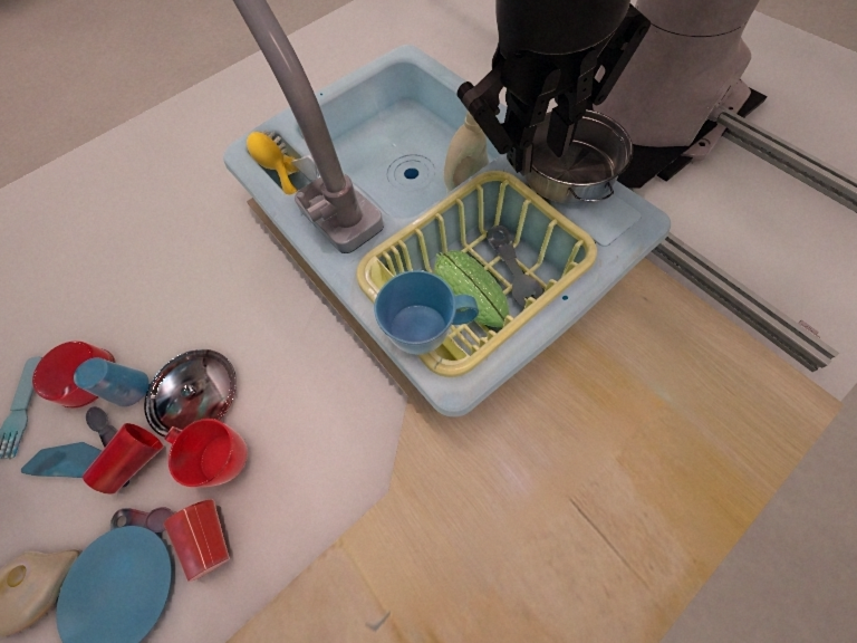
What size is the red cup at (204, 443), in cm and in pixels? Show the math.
Physical span ≈ 6.1 cm
Opposite edges: (200, 419), (213, 485)
Span in the image = √((213 − 200)² + (485 − 419)²) = 67 px
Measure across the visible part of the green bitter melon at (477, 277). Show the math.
Physical span ≈ 7.9 cm
Opposite edges: (451, 250), (508, 309)
Span in the image = √((508 − 451)² + (309 − 250)²) = 82 px
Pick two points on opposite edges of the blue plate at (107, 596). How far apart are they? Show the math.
Physical span ≈ 10.0 cm
Opposite edges: (62, 584), (170, 584)
Span in the image = 170 − 62 = 108 px
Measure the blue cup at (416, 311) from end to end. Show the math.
Physical span ≈ 5.9 cm
Opposite edges: (386, 334), (449, 286)
Span in the image = √((449 − 386)² + (334 − 286)²) = 79 px
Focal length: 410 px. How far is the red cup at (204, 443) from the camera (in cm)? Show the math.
Depth = focal length × physical span ÷ span in the image = 410 × 6.1 ÷ 67 = 37.3 cm
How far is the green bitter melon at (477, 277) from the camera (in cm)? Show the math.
Depth = focal length × physical span ÷ span in the image = 410 × 7.9 ÷ 82 = 39.5 cm
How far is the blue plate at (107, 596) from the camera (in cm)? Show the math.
Depth = focal length × physical span ÷ span in the image = 410 × 10.0 ÷ 108 = 38.0 cm
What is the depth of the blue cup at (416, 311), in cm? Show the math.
Depth = focal length × physical span ÷ span in the image = 410 × 5.9 ÷ 79 = 30.6 cm
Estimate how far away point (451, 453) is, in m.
0.381
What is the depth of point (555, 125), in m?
0.340
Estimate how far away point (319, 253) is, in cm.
38.5
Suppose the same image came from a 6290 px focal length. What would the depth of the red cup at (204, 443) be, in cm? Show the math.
Depth = focal length × physical span ÷ span in the image = 6290 × 6.1 ÷ 67 = 572.7 cm
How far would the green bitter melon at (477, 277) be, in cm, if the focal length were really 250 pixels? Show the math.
Depth = focal length × physical span ÷ span in the image = 250 × 7.9 ÷ 82 = 24.1 cm
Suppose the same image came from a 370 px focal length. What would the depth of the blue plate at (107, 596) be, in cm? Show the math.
Depth = focal length × physical span ÷ span in the image = 370 × 10.0 ÷ 108 = 34.3 cm
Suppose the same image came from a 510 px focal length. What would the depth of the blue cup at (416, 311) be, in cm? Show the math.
Depth = focal length × physical span ÷ span in the image = 510 × 5.9 ÷ 79 = 38.1 cm
